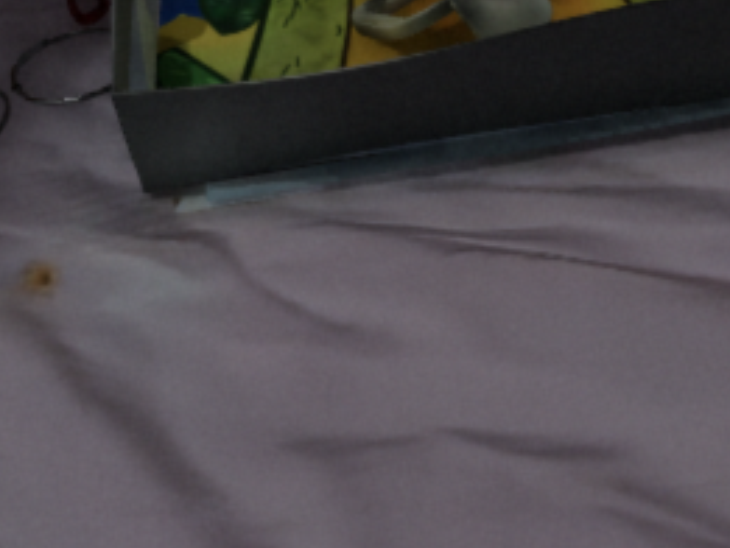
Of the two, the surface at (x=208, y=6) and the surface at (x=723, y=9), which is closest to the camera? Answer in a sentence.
In this photo, of the surface at (x=208, y=6) and the surface at (x=723, y=9), the one closer to the camera is the surface at (x=723, y=9).
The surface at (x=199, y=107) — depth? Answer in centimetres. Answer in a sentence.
In camera coordinates, the surface at (x=199, y=107) has a depth of 26.3 centimetres.
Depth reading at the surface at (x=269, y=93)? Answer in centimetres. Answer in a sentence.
Relative to the camera, the surface at (x=269, y=93) sits at a depth of 26.0 centimetres.
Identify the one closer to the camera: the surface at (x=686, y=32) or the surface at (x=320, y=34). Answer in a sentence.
Out of the surface at (x=686, y=32) and the surface at (x=320, y=34), closest to the camera is the surface at (x=686, y=32).
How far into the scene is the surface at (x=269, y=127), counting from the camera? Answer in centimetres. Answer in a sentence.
The camera's distance to the surface at (x=269, y=127) comes out to 27.2 centimetres.
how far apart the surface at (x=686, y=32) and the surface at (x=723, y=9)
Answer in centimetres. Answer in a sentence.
Measured in 3D, the distance from the surface at (x=686, y=32) to the surface at (x=723, y=9) is 0.9 centimetres.
